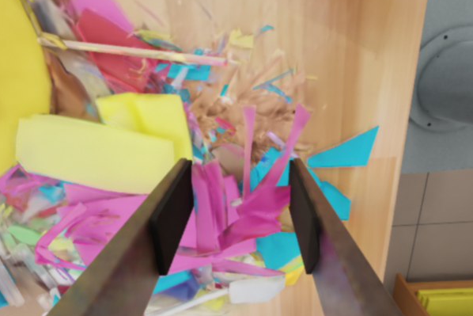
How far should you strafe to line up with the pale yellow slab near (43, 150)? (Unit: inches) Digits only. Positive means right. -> -6.0
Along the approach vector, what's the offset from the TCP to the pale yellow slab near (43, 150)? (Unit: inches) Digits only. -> 1.5
